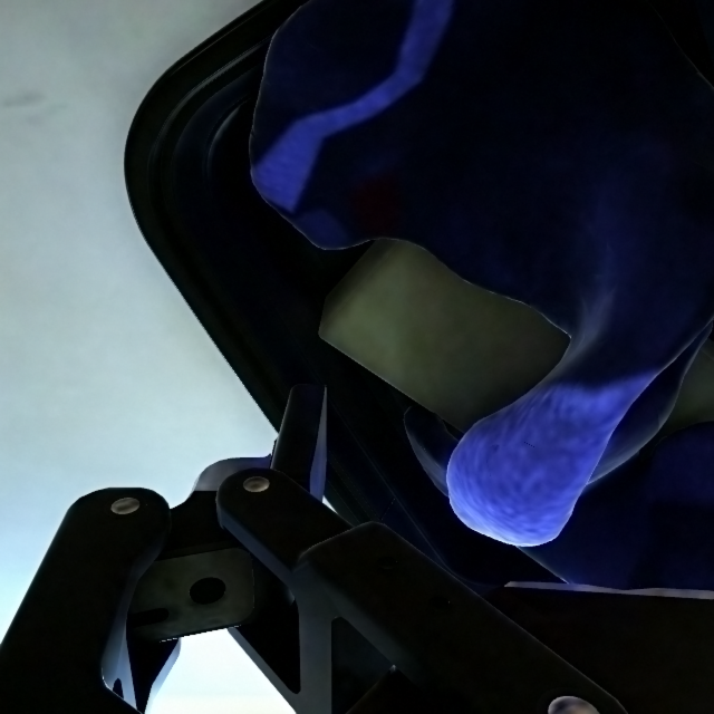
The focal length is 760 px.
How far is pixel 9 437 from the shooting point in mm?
287

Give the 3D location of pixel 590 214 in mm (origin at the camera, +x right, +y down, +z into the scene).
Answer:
(47, -29, 154)

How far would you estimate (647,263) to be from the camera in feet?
0.457

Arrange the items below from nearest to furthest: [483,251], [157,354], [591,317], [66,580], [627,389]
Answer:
[66,580], [627,389], [591,317], [483,251], [157,354]

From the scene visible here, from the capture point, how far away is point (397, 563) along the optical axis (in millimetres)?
89

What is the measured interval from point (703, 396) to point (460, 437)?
8.3cm

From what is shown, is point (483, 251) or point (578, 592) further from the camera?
point (483, 251)

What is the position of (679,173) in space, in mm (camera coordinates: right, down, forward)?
(61, -34, 142)

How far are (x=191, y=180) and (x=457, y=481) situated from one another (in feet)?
0.318

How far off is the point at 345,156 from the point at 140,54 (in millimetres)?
71

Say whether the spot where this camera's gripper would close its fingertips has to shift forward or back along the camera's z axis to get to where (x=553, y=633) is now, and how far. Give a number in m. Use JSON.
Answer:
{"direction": "back", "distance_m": 0.081}

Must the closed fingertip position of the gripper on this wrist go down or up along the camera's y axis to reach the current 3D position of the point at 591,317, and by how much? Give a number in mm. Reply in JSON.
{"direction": "up", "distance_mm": 18}

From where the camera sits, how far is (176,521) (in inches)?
4.47

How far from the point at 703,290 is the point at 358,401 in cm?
12.8

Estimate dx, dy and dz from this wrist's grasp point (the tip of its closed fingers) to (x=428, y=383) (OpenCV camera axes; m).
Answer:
(-0.016, -0.002, 0.059)

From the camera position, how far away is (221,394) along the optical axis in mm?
269

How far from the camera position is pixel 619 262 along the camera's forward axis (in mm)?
146

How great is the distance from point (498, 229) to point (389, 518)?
0.361 feet

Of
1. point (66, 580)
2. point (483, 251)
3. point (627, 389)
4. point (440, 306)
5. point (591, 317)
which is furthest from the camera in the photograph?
point (440, 306)

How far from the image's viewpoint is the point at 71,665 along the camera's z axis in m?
0.080

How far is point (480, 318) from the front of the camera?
21.5cm

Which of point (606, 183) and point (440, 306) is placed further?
point (440, 306)

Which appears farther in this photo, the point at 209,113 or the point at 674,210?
the point at 209,113

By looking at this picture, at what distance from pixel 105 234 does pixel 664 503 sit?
0.190 m

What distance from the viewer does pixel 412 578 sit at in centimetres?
8.6

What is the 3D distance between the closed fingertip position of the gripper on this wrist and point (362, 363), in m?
0.068

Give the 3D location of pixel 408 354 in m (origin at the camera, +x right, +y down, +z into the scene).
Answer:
(0.015, -0.001, 0.223)
